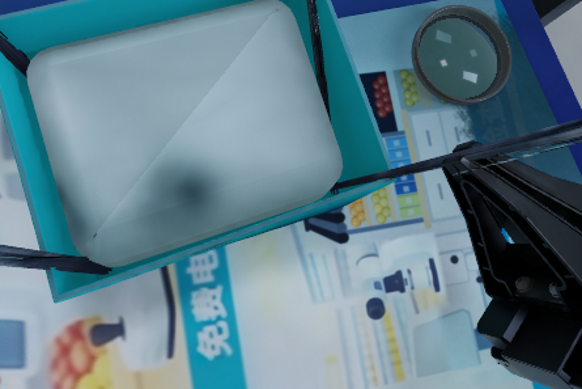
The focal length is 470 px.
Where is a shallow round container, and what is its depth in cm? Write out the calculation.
Position in the image: (454, 64)
Edge pixels: (425, 19), (498, 92)
Apparent size = √((498 - 425)² + (92 - 19)²) = 103 px
Physical size ≈ 9.0 cm
Distance from the camera = focal length · physical size / apparent size = 470 · 9.0 / 103 = 41.1 cm
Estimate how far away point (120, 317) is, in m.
0.34
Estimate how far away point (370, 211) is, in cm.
38.6
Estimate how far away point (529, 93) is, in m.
0.43
